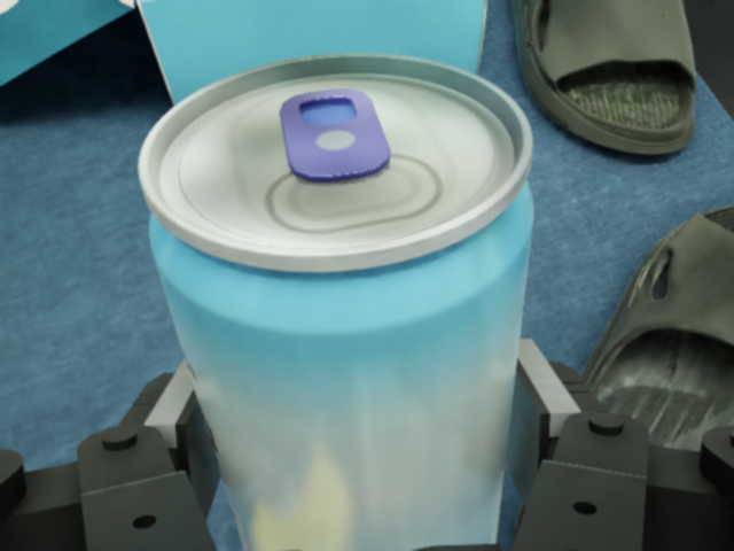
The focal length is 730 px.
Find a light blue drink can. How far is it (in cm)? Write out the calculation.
Position in the image: (334, 435)
Edges: (167, 301), (524, 301)
Span in pixels = 524 - 167 = 357 px
Physical span ≈ 4.8 cm
Depth = focal length * physical span / span in pixels = 730 * 4.8 / 357 = 9.8 cm
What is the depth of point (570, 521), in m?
0.077
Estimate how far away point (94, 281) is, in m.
0.438
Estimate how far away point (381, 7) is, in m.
0.419
